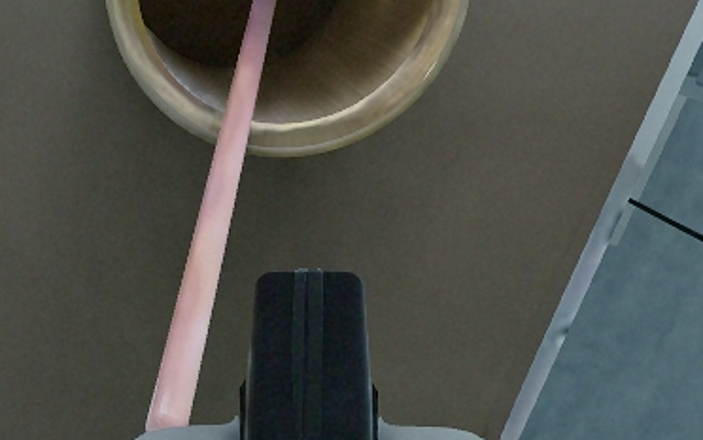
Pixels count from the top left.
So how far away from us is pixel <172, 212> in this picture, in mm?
443 mm
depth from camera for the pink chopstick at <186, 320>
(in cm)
25.1 cm
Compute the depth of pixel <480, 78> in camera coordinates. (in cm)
45.3 cm
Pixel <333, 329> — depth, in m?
0.137 m
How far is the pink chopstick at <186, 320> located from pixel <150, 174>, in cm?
19.4 cm
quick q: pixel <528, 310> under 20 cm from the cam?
no
